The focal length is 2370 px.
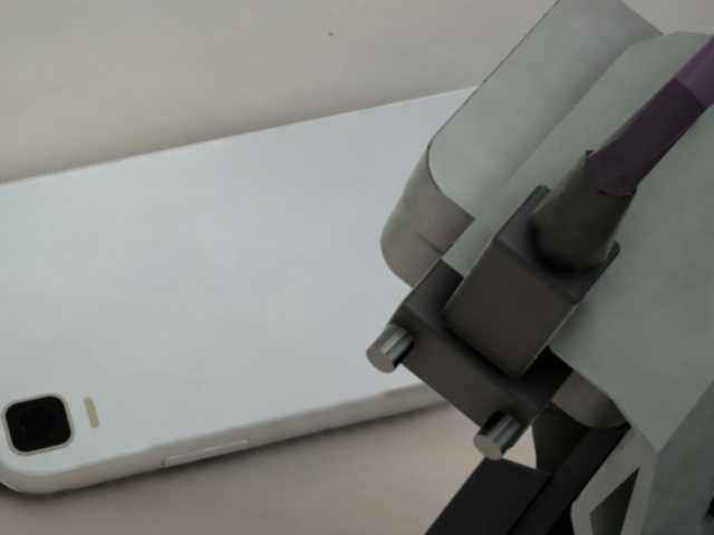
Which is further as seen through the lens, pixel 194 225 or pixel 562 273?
pixel 194 225

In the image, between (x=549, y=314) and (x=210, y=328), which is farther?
(x=210, y=328)

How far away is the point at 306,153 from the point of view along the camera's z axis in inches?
20.21

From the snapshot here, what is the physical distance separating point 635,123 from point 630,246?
3.9cm

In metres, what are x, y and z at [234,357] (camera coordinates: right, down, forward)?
(-0.025, 0.018, 0.481)

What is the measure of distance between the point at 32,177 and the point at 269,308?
61mm

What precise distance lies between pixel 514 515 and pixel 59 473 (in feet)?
0.535

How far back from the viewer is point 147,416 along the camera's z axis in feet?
1.549

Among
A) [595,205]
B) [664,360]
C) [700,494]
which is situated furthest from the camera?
[700,494]

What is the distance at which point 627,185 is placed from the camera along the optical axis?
256mm

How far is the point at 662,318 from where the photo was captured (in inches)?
11.27

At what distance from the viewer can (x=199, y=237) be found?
1.636 ft

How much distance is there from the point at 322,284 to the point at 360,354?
1.9 centimetres

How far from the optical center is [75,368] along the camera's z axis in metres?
0.478

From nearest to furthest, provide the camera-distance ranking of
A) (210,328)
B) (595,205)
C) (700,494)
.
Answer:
(595,205), (700,494), (210,328)

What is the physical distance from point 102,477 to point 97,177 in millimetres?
72

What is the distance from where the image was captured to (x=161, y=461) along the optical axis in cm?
47.0

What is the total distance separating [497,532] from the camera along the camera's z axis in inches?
12.64

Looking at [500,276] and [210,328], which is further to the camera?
[210,328]

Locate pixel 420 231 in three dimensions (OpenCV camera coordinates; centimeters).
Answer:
(0.8, -0.5, 29.8)

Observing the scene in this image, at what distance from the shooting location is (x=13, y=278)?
1.609 feet

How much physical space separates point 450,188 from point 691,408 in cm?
4.0

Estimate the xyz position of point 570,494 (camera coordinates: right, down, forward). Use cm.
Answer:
(2.9, 3.1, 32.3)
